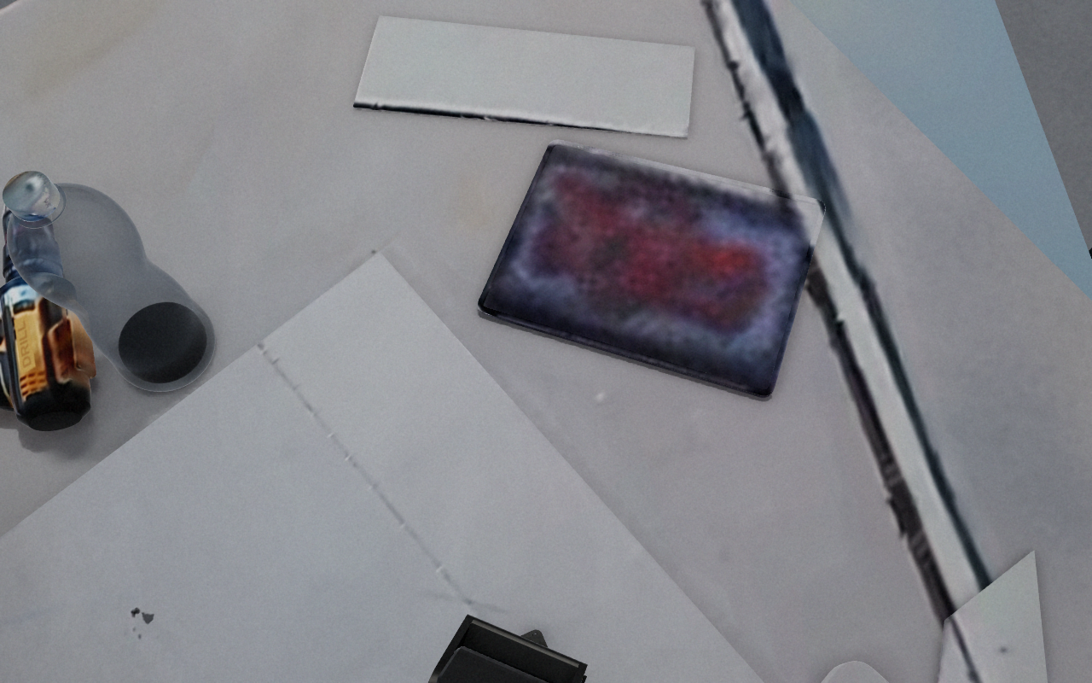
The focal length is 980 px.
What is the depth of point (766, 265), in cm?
84.0
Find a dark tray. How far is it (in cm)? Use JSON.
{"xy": [660, 238], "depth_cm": 85.3}
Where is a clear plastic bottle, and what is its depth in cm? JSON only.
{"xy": [92, 239], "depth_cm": 63.7}
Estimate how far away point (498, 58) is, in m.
0.932
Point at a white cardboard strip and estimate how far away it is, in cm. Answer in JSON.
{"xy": [460, 79], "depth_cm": 92.3}
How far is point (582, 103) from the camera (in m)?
0.910
